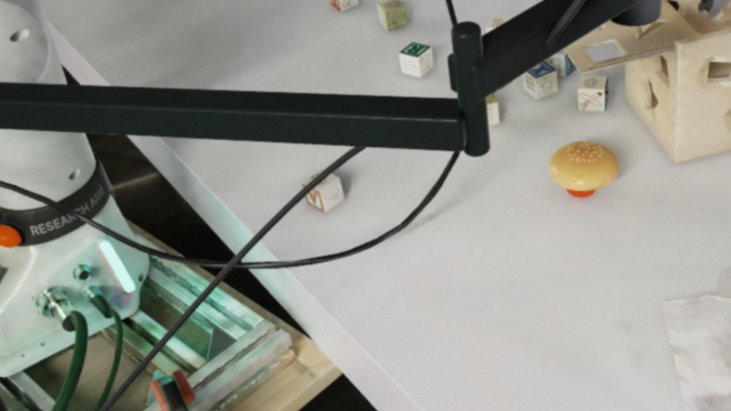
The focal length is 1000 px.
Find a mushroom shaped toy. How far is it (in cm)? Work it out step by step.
Position in the image: (574, 160)
Opposite edges: (548, 166), (619, 166)
Size in pixels = 619 - 548 = 71 px
Physical size ≈ 7.0 cm
Distance = focal length × physical size / size in pixels = 1000 × 7.0 / 71 = 98.6 cm
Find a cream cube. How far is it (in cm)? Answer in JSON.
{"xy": [592, 95], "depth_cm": 114.1}
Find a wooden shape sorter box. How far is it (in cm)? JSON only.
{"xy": [656, 79], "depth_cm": 104.9}
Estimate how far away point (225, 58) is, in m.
1.378
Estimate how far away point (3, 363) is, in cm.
101.6
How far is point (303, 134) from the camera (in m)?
0.512
